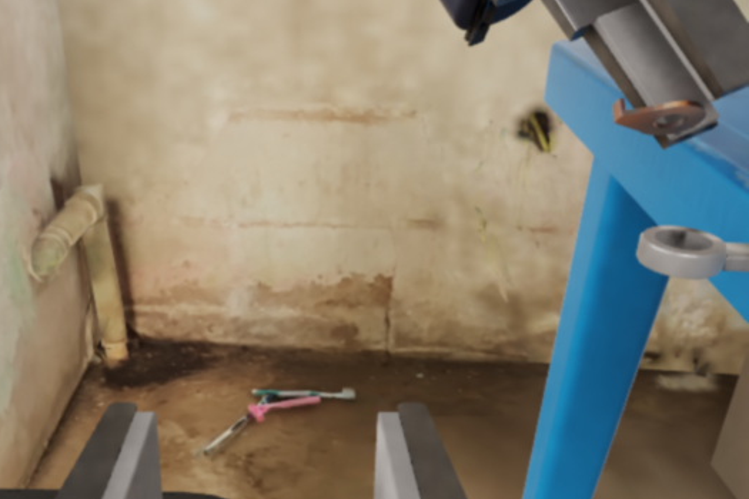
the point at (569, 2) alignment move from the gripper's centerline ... right 4 inches; up 3 inches
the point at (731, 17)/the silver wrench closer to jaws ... the silver wrench
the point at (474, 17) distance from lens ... 12 inches
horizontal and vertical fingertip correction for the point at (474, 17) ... right 3 inches; up 2 inches
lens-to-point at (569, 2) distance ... 10 inches
